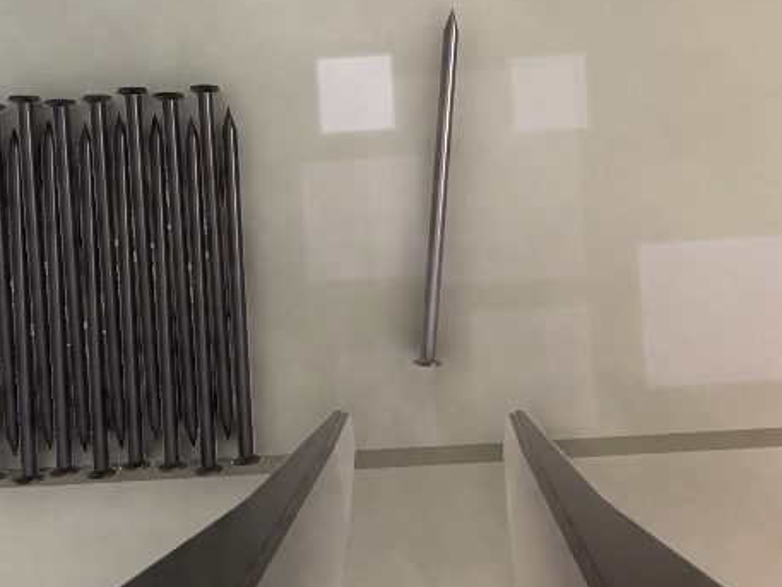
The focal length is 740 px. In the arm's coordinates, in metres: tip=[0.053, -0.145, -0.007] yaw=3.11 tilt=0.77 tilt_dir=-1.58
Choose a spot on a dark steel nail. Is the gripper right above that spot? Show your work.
Dark steel nail: pixel (230, 136)
Spot straight below the gripper: (434, 384)
Gap right in the image ≈ -0.043 m
Gap up in the image ≈ 0.053 m
Image right, in the arm's axes = (cos(yaw), sin(yaw)) = (cos(3.11), sin(3.11)) = (-1.000, 0.032)
Image up, in the arm's axes = (-sin(yaw), cos(yaw)) = (-0.032, -1.000)
Move = gap right × image right + gap up × image up = -0.043 × (-1.000, 0.032) + 0.053 × (-0.032, -1.000) = (0.041, -0.054) m
New position = tip + move = (0.053, -0.145) + (0.041, -0.054) = (0.094, -0.199) m
Distance to move = √(0.041² + (-0.054)²) = 0.068 m
Lined up (within 0.02 m)? 0.068 ≥ 0.02, so no
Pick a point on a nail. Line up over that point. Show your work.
Nail: pixel (139, 192)
Spot straight below the gripper: (434, 384)
Gap right in the image ≈ -0.061 m
Gap up in the image ≈ 0.041 m
Image right, in the arm's axes = (cos(yaw), sin(yaw)) = (cos(3.11), sin(3.11)) = (-1.000, 0.032)
Image up, in the arm's axes = (-sin(yaw), cos(yaw)) = (-0.032, -1.000)
Move = gap right × image right + gap up × image up = -0.061 × (-1.000, 0.032) + 0.041 × (-0.032, -1.000) = (0.060, -0.043) m
New position = tip + move = (0.053, -0.145) + (0.060, -0.043) = (0.113, -0.188) m
Distance to move = √(0.060² + (-0.043)²) = 0.074 m
Lined up already (within 0.02 m)? 0.074 ≥ 0.02, so no
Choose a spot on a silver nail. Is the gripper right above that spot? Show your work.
Silver nail: pixel (444, 100)
Spot straight below the gripper: (434, 384)
Gap right in the image ≈ 0.002 m
Gap up in the image ≈ 0.060 m
Image right, in the arm's axes = (cos(yaw), sin(yaw)) = (cos(3.11), sin(3.11)) = (-1.000, 0.032)
Image up, in the arm's axes = (-sin(yaw), cos(yaw)) = (-0.032, -1.000)
Move = gap right × image right + gap up × image up = 0.002 × (-1.000, 0.032) + 0.060 × (-0.032, -1.000) = (-0.004, -0.060) m
New position = tip + move = (0.053, -0.145) + (-0.004, -0.060) = (0.049, -0.205) m
Distance to move = √((-0.004)² + (-0.060)²) = 0.060 m
Lined up (within 0.02 m)? 0.060 ≥ 0.02, so no
